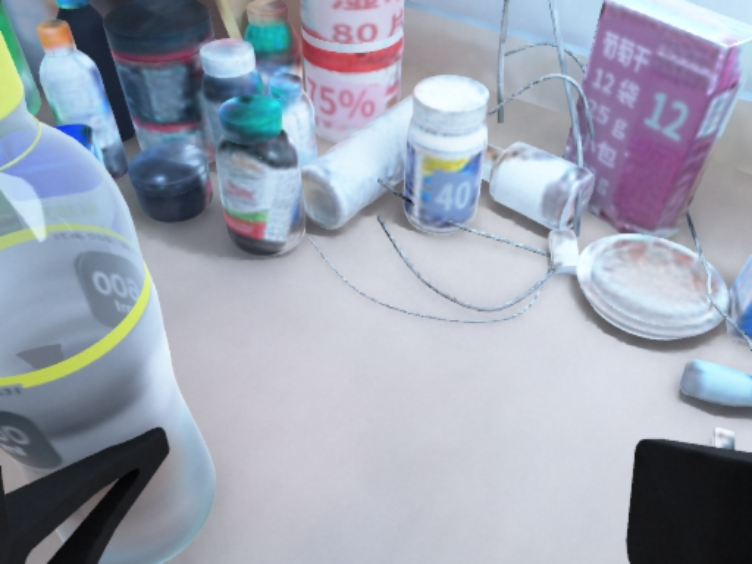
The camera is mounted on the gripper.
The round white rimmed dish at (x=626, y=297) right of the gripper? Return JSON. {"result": true}
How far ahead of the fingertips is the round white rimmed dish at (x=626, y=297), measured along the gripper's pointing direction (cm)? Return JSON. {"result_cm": 35.1}
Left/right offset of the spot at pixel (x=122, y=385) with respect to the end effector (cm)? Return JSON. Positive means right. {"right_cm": -7.7}
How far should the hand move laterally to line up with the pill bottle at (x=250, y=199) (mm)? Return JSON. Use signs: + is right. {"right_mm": -81}
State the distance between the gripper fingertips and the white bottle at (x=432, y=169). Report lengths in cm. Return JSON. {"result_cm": 39.4}
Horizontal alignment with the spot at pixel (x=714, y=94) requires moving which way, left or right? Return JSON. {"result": "right"}
